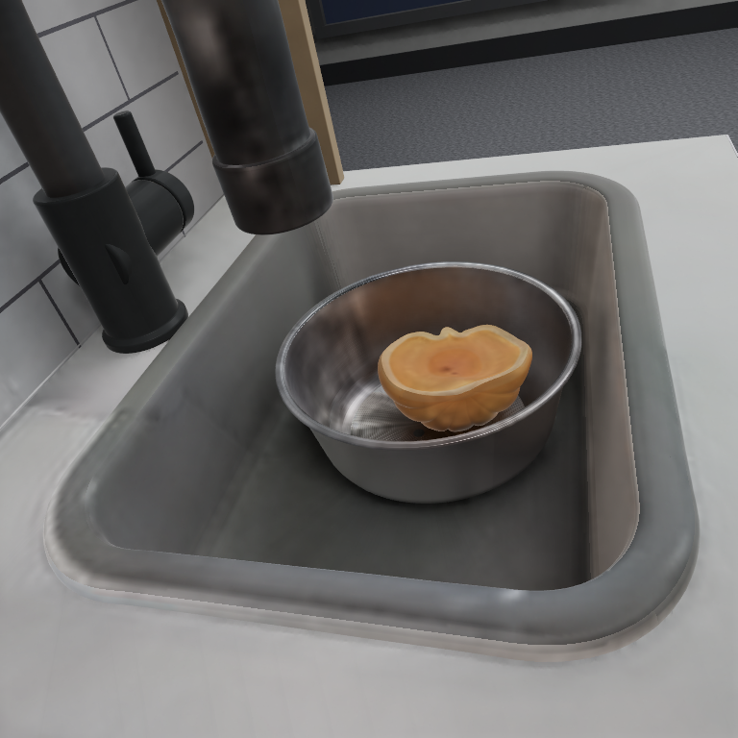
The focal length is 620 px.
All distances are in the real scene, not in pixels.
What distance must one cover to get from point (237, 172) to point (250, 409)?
161 mm

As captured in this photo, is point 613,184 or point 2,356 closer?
point 2,356

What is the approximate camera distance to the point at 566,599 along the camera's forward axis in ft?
0.433

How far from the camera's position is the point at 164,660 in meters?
0.145

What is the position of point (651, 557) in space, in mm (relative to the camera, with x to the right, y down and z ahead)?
(62, 41, 135)

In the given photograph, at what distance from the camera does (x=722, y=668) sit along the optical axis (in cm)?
12.1

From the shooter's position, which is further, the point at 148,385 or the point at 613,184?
the point at 613,184

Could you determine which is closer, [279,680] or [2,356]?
[279,680]

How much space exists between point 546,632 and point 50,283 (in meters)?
0.226

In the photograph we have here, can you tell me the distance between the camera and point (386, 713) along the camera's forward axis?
0.414 ft

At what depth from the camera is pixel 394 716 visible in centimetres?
12.6

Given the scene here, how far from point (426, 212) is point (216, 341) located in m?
0.133

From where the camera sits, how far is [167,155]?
1.064 feet

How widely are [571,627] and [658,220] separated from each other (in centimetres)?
19.0

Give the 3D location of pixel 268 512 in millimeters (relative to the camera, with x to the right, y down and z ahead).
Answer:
(-41, 59, 254)

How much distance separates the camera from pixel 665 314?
20.8 centimetres

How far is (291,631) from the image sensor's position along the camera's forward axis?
0.144 meters
